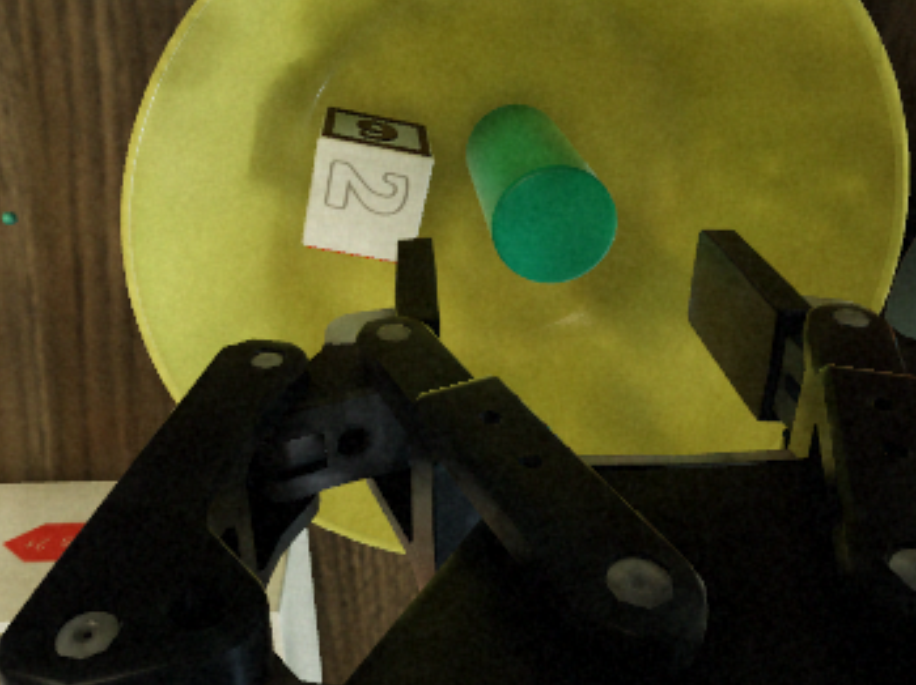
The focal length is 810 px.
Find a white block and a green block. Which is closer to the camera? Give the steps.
White block: pixel (391, 173), depth ≈ 20.6 cm
Green block: pixel (571, 226), depth ≈ 18.1 cm
Comparison: 18.1 < 20.6
Closer to the camera: green block
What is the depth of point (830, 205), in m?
0.195
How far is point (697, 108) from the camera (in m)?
0.223
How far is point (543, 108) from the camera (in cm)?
23.2
